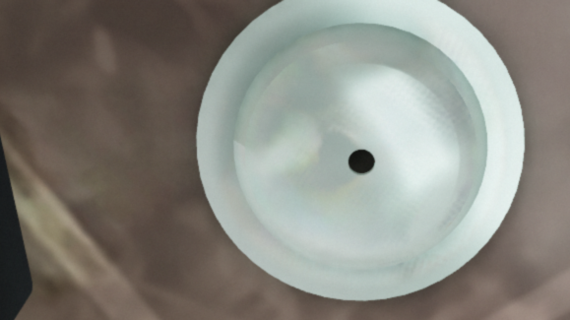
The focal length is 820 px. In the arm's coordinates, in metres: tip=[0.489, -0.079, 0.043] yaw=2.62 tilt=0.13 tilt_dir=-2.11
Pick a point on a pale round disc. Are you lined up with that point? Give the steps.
Pale round disc: pixel (262, 165)
Spot straight below the gripper: (355, 107)
Gap right in the picture ≈ -0.014 m
Gap up in the picture ≈ -0.009 m
Picture right, in the arm's axes = (cos(yaw), sin(yaw)) = (cos(2.62), sin(2.62)) = (-0.867, 0.498)
Picture up, in the arm's axes = (-sin(yaw), cos(yaw)) = (-0.498, -0.867)
Move = gap right × picture right + gap up × picture up = -0.014 × (-0.867, 0.498) + (-0.009) × (-0.498, -0.867) = (0.017, 0.001) m
New position = tip + move = (0.489, -0.079) + (0.017, 0.001) = (0.506, -0.078) m
Length of the move = √(0.017² + 0.001²) = 0.017 m
Lined up (within 0.02 m)? 0.017 < 0.02, so yes
